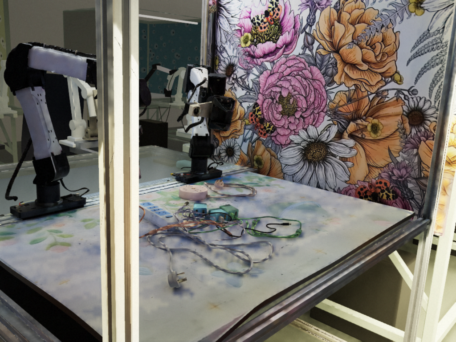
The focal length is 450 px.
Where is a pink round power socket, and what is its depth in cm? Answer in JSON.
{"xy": [195, 190], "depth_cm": 146.9}
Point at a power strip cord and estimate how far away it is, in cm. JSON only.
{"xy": [167, 248], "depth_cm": 103.5}
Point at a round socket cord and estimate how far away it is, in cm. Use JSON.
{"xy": [238, 196], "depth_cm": 149.4}
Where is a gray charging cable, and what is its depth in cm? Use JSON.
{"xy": [191, 211], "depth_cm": 125.7}
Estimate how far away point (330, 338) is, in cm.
177.9
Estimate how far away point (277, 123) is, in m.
1.848
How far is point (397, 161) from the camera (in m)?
1.535
